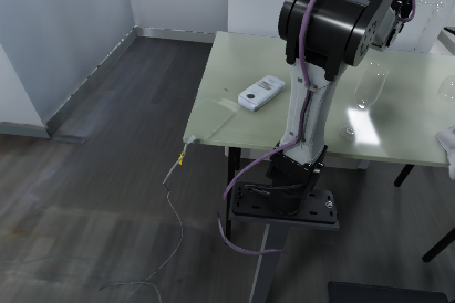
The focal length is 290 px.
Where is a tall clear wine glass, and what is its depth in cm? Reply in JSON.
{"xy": [376, 76], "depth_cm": 60.5}
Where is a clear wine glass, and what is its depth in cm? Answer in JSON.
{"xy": [451, 92], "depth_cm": 85.9}
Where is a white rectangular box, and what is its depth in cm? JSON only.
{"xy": [257, 101], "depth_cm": 76.8}
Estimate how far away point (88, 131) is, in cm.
168.3
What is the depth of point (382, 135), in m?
0.747
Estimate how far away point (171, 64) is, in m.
2.286
